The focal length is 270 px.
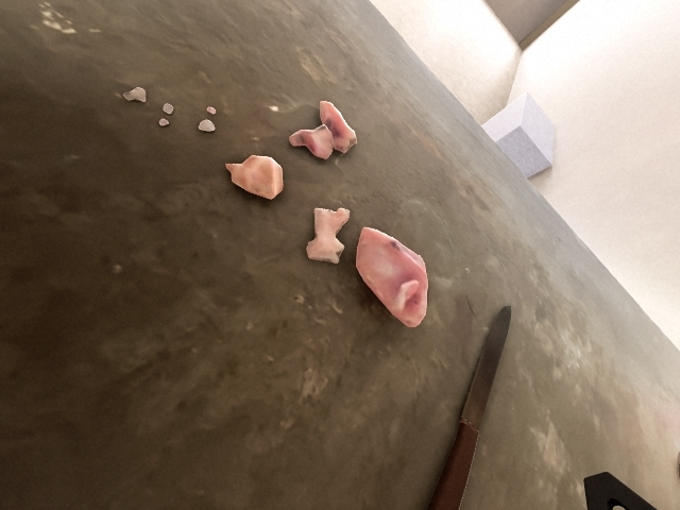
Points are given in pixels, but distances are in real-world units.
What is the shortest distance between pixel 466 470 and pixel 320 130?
14.04 inches

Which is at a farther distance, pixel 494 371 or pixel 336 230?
pixel 494 371

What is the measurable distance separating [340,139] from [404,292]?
18.0cm

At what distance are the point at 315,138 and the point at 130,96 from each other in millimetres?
155

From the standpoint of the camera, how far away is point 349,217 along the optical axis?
27.9 cm

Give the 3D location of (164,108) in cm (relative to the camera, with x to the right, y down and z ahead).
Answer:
(-14.6, -12.1, 22.3)

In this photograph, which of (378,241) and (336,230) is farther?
(336,230)

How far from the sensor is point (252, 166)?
0.751 ft

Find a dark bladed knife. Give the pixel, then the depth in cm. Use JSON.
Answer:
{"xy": [451, 477], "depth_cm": 23.6}

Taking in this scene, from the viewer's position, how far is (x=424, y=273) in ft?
0.81

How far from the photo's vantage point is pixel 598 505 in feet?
0.48

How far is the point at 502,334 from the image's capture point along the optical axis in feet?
1.13

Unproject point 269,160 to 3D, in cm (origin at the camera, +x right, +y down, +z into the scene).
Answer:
(-6.3, -8.4, 24.0)

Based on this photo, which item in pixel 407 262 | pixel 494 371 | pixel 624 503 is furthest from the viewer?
pixel 494 371

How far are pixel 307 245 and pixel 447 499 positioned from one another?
0.804 ft

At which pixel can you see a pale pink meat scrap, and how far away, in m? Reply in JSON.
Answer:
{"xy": [326, 226], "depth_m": 0.259}

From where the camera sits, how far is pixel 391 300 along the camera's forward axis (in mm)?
222

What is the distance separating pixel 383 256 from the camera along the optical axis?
0.23 metres

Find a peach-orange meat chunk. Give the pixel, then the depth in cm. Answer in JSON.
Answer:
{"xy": [267, 180], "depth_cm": 23.2}

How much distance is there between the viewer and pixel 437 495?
0.751 feet
